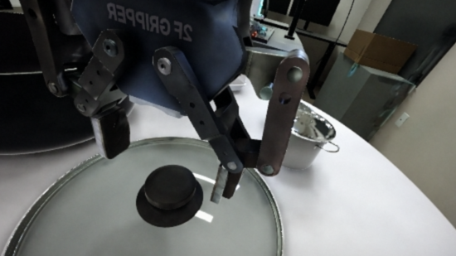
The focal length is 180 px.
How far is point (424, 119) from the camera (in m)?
1.224
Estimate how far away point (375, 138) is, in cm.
162.9
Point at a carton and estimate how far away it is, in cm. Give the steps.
Position in the image: (391, 45)
Opposite edges: (349, 39), (409, 56)
Size in the image = √((409 - 349)² + (56 - 39)²) = 62 px
Physical size ≈ 53.7 cm
Depth = focal length · physical size / size in the image = 180 · 53.7 / 62 = 155.9 cm
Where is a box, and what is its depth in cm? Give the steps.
Position in the image: (361, 61)
Opposite edges: (343, 52), (397, 72)
Size in the image = √((397 - 343)² + (72 - 52)²) = 58 px
Physical size ≈ 54.6 cm
Depth = focal length · physical size / size in the image = 180 · 54.6 / 58 = 169.4 cm
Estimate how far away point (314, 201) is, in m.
0.254
